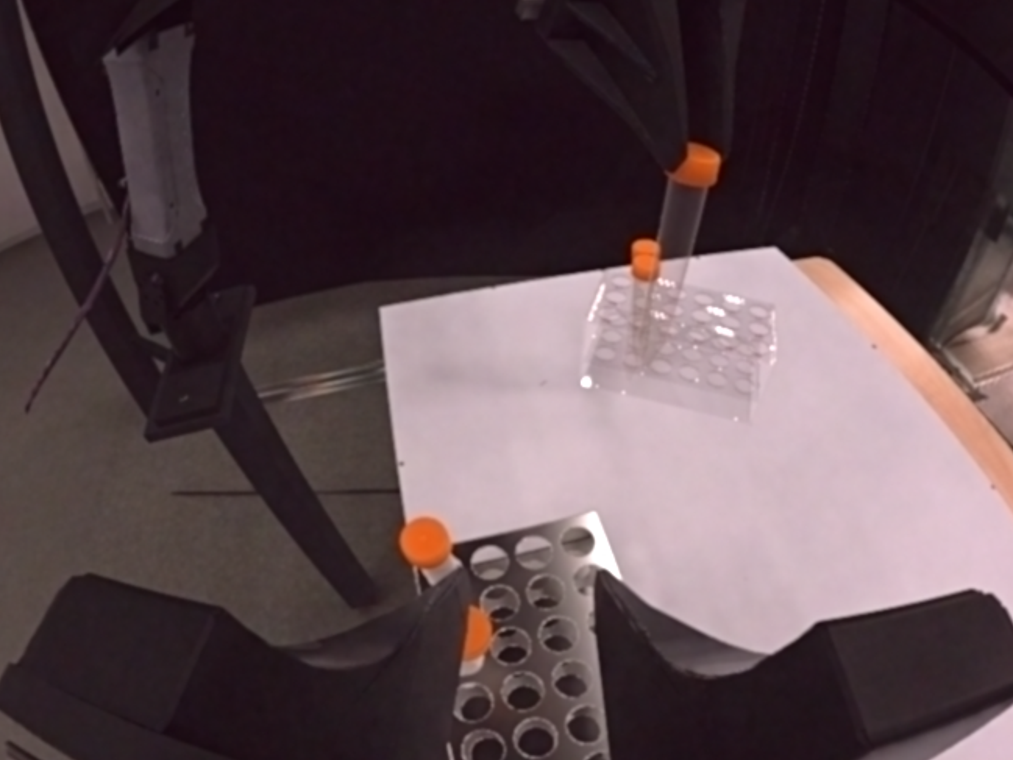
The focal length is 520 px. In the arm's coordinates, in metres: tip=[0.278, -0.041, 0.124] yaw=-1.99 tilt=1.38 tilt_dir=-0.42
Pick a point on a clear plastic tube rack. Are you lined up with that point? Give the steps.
Clear plastic tube rack: pixel (673, 370)
Going straight down, the gripper lands at: (537, 665)
Gap right in the image: about 0.107 m
Gap up in the image: about 0.243 m
Image right, in the arm's axes = (cos(yaw), sin(yaw)) = (cos(-1.99), sin(-1.99)) = (-0.407, -0.913)
Image up, in the arm's axes = (-sin(yaw), cos(yaw)) = (0.913, -0.407)
Move = gap right * image right + gap up * image up = 0.107 * (-0.407, -0.913) + 0.243 * (0.913, -0.407) = (0.178, -0.197) m
Goal = tip + move = (0.278, -0.041) + (0.178, -0.197) = (0.456, -0.238) m
Distance to move = sqrt(0.178^2 + (-0.197)^2) = 0.266 m
Lined up (within 0.02 m)? 0.266 >= 0.02, so no
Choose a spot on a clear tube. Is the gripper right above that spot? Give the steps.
Clear tube: pixel (684, 205)
Going straight down, the gripper lands at: (537, 665)
Gap right in the image: about 0.060 m
Gap up in the image: about 0.128 m
Image right, in the arm's axes = (cos(yaw), sin(yaw)) = (cos(-1.99), sin(-1.99)) = (-0.407, -0.913)
Image up, in the arm's axes = (-sin(yaw), cos(yaw)) = (0.913, -0.407)
Move = gap right * image right + gap up * image up = 0.060 * (-0.407, -0.913) + 0.128 * (0.913, -0.407) = (0.092, -0.107) m
Goal = tip + move = (0.278, -0.041) + (0.092, -0.107) = (0.370, -0.148) m
Distance to move = sqrt(0.092^2 + (-0.107)^2) = 0.141 m
Lined up (within 0.02 m)? 0.141 >= 0.02, so no
